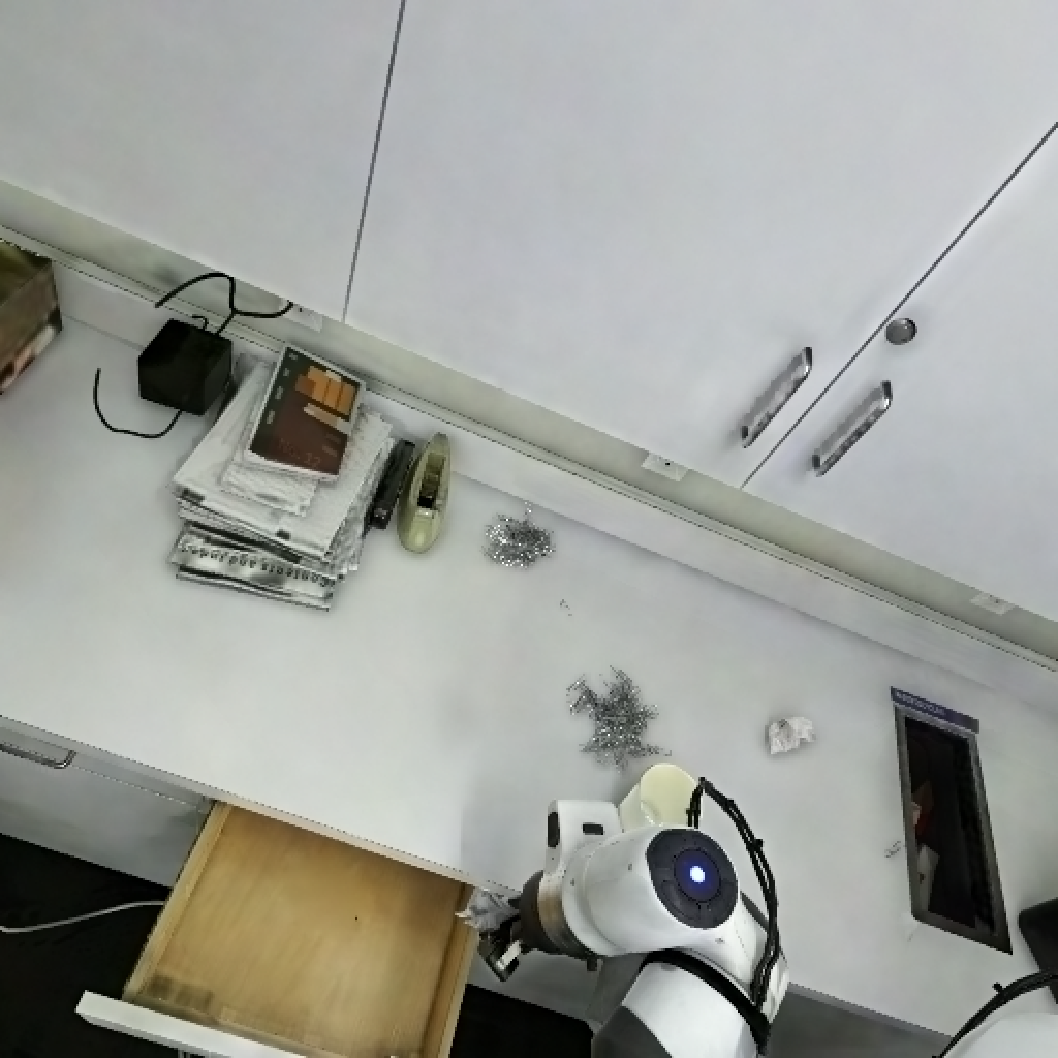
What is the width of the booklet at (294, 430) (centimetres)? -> About 12.7 cm.
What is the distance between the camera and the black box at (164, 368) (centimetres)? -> About 113.1 cm.
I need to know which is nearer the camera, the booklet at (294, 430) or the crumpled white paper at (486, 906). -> The crumpled white paper.
